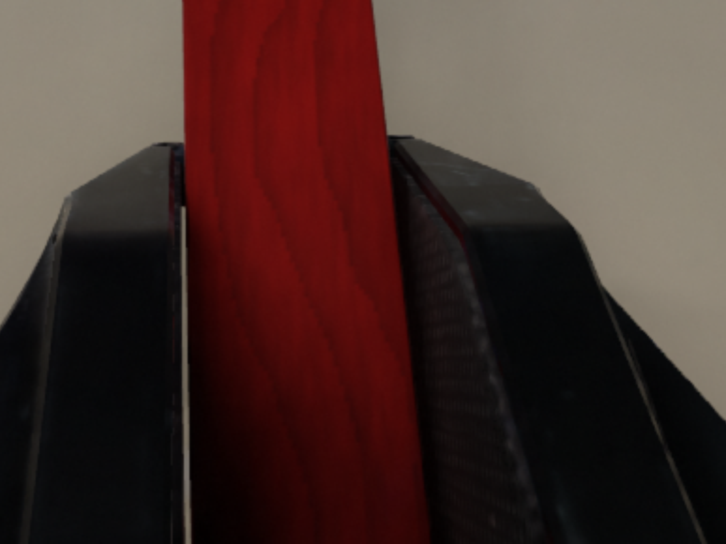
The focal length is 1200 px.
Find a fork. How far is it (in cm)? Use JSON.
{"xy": [327, 408], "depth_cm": 8.4}
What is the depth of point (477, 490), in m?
0.07
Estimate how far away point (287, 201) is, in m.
0.09
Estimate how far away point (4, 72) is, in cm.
16.2
